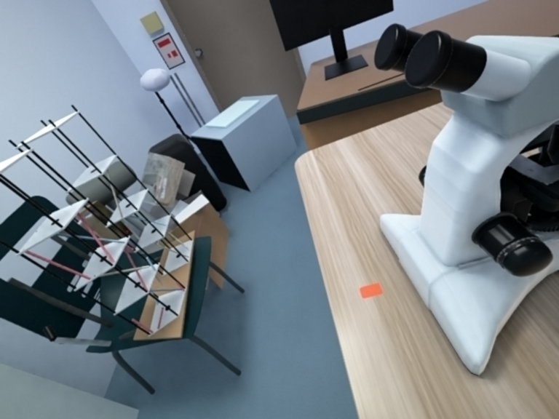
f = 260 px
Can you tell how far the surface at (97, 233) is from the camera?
130.1 centimeters
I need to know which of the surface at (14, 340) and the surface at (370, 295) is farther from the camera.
the surface at (14, 340)
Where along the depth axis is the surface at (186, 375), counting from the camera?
122.4 centimeters
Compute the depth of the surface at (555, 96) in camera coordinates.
19.7 centimeters
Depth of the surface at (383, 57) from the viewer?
22.8 centimeters
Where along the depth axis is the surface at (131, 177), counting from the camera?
149.2 centimeters
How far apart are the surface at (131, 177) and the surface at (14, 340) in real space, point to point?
85.9 centimeters
